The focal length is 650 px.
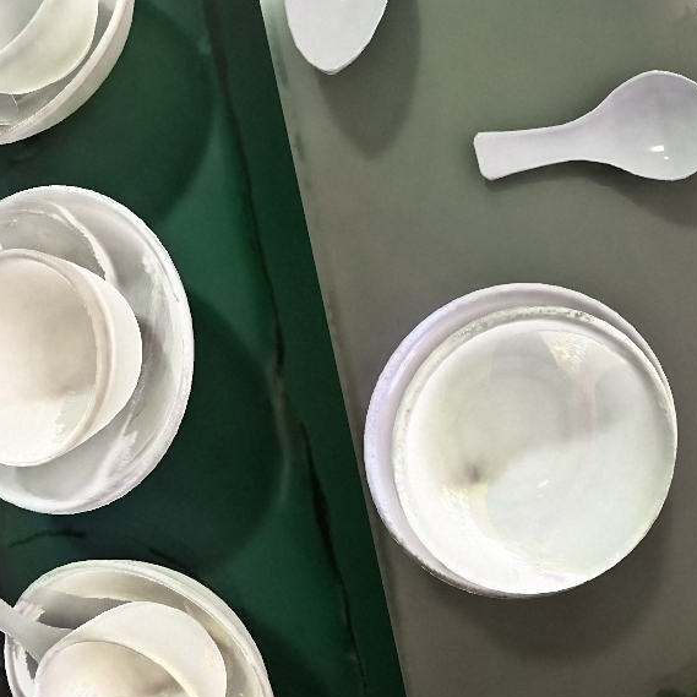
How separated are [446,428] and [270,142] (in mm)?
133

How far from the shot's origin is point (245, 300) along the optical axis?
24.9 cm

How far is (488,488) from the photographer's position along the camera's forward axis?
18.9 centimetres

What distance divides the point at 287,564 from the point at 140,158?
0.176m

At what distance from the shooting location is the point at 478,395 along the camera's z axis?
190 mm

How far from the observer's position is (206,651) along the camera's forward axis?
0.217 m

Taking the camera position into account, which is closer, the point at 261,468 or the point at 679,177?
the point at 679,177

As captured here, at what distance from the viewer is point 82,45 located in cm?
22.3

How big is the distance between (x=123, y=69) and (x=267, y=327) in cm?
13.0

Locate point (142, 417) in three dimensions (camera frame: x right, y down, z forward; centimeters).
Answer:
(-7.9, 2.5, 23.9)

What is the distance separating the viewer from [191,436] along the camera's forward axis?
253mm

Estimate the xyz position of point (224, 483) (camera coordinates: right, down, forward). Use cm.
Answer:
(-5.0, 5.3, 25.2)

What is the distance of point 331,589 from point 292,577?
0.017 m

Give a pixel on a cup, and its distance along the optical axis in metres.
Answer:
(157, 675), 0.245 metres

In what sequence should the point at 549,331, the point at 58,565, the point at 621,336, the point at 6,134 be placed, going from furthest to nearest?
the point at 58,565 > the point at 6,134 > the point at 549,331 > the point at 621,336

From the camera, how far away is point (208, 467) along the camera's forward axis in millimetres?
253

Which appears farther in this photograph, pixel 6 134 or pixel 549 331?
pixel 6 134

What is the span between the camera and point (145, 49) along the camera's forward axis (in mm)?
249
